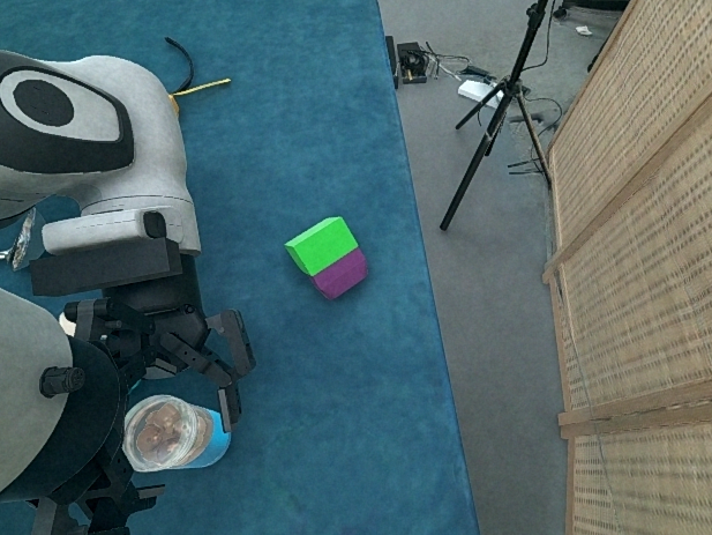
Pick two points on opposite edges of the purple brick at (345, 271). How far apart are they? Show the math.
True size ≈ 6.3 cm
Edges: (316, 288), (365, 261)
Size in pixels = sqrt((365 - 316)^2 + (288 - 261)^2) = 56 px
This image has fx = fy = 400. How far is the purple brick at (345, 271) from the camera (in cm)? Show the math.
Depth = focal length * true size / size in pixels = 400 * 6.3 / 56 = 45.0 cm
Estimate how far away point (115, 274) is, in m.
0.287
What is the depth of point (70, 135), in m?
0.280
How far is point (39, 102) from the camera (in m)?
0.269
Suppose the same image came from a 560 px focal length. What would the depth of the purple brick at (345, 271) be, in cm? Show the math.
Depth = focal length * true size / size in pixels = 560 * 6.3 / 56 = 63.0 cm
